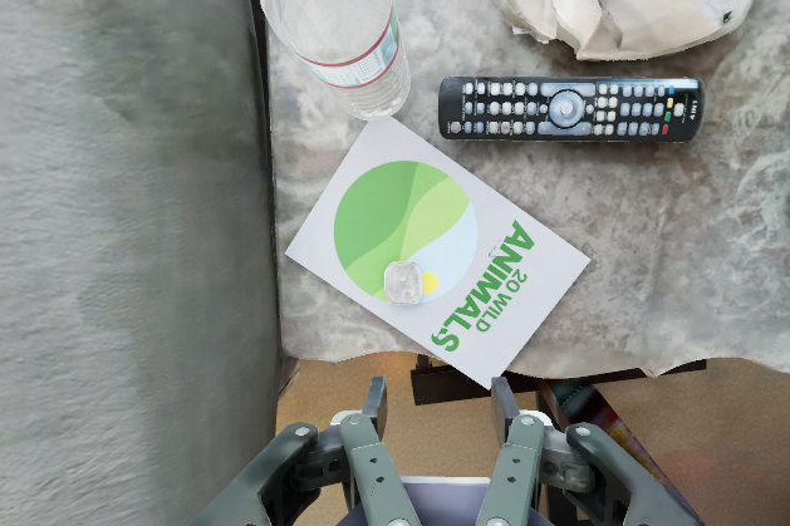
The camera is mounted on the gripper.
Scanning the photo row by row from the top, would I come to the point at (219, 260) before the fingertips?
yes
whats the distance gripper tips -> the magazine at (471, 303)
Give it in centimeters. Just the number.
16.9
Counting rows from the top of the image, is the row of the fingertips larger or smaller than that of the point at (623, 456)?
smaller
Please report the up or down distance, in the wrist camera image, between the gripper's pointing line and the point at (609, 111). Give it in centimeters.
up 15.9
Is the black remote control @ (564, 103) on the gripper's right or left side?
right
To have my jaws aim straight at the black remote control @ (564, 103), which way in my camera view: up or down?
up
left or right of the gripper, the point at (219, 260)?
left
